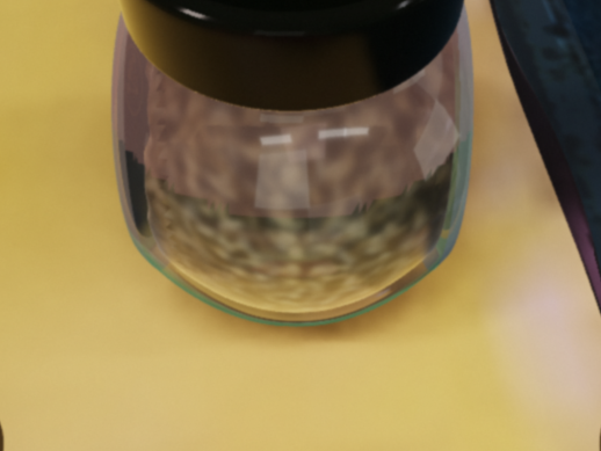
* **range delta the surface at (412, 444) minus the surface at (265, 71):** 62 millimeters.
* **the surface at (27, 263) minus the surface at (368, 62) depth:** 87 millimeters.
* **the surface at (360, 37) depth:** 106 millimeters.
